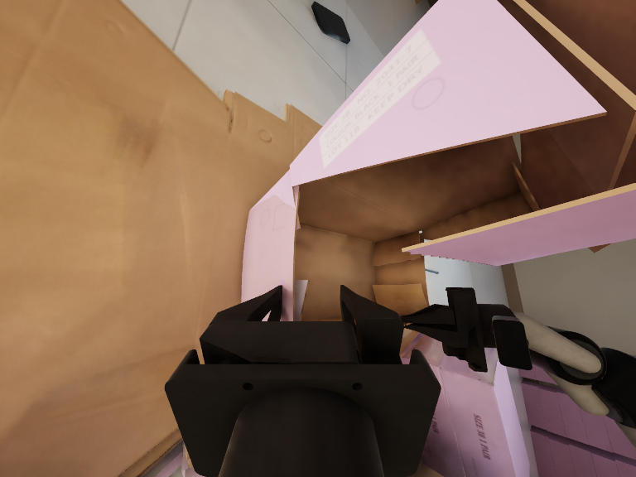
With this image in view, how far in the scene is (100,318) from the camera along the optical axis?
0.539 ft

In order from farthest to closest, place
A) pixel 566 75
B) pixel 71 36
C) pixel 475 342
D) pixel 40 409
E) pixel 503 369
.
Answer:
1. pixel 503 369
2. pixel 475 342
3. pixel 71 36
4. pixel 40 409
5. pixel 566 75

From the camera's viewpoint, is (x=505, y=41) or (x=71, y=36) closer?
(x=505, y=41)

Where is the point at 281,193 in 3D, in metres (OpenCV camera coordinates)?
(-0.037, -0.046, 0.207)

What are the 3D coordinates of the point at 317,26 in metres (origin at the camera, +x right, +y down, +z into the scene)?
(-0.001, -0.629, 0.605)

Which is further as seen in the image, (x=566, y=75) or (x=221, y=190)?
(x=221, y=190)

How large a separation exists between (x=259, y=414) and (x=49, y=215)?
0.717 ft

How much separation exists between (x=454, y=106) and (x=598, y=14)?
0.051 m

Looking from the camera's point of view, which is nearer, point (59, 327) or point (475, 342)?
point (59, 327)

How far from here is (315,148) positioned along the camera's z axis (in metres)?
0.163

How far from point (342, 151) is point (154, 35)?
275 millimetres

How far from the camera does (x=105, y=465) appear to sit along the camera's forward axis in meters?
0.153

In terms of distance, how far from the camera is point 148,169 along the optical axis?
0.203m

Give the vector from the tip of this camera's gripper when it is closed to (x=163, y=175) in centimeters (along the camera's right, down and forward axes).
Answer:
(-15.3, -11.1, 3.0)

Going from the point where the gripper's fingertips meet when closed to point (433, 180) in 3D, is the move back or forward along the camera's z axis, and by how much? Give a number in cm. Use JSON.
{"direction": "forward", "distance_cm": 7.0}

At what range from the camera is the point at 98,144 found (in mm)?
181

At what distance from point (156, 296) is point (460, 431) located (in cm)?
71.1

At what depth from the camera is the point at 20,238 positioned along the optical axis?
14.6cm

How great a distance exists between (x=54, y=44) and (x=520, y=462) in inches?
39.92

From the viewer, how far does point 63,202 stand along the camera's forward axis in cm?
16.2

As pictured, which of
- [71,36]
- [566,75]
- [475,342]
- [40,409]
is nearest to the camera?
[566,75]

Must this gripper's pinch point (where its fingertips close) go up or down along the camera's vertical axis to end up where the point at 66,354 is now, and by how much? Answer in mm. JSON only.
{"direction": "down", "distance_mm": 39}

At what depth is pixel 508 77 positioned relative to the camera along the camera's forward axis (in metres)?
0.074

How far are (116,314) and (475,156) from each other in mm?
372

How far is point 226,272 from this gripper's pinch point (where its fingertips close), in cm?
11.4

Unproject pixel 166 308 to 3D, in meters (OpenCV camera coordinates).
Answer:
(-0.144, 0.066, 0.193)

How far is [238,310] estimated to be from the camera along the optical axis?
109mm
